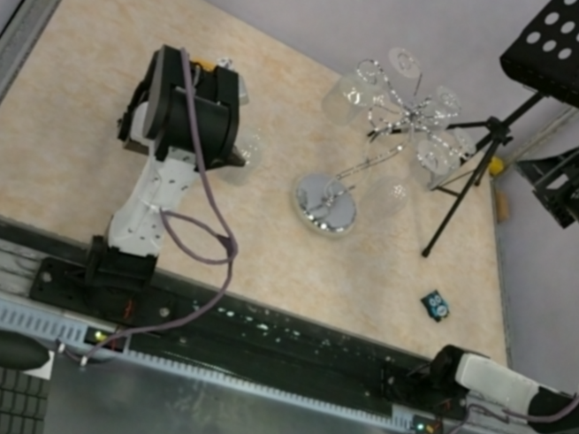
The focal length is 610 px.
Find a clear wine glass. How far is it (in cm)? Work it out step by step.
Location: (334, 104)
Endpoints: (327, 119), (377, 69)
Span in pixels = √((377 − 327)² + (119 − 69)²) = 71 px
Actual span ≈ 12.8 cm
Depth = focal length × actual span / span in pixels = 610 × 12.8 / 71 = 110.0 cm
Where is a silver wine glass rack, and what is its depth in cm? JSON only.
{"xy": [322, 190], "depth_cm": 127.3}
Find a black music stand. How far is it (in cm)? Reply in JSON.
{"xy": [568, 79], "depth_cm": 116.1}
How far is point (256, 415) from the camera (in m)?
0.973
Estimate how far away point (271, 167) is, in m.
1.256
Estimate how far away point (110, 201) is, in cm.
101.3
